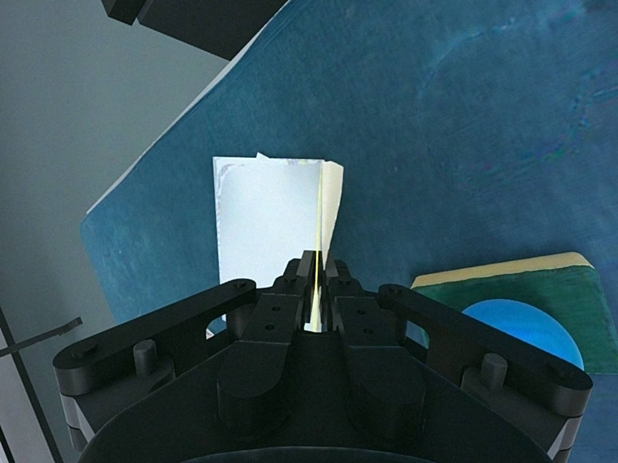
[request] The surface at (225, 284) or the surface at (203, 32), which one's closer?
A. the surface at (225, 284)
B. the surface at (203, 32)
[reply] A.
[request] Between the surface at (567, 337) and the surface at (203, 32), how far is it?
A. 51.8 cm
B. 30.8 cm
[reply] A.
[request] Please determine how far apart the surface at (357, 293) and the surface at (275, 188) are.
A. 41.0 cm
B. 20.5 cm
[reply] B.
[request] Where along the depth axis is the surface at (117, 409), counting from the camera?
A. 8.9 cm
B. 18.3 cm
C. 6.2 cm
D. 12.8 cm
[reply] C.
[request] How far is the surface at (306, 193) from where the picture was taken?
A. 27.0 cm
B. 16.3 cm
[reply] A.
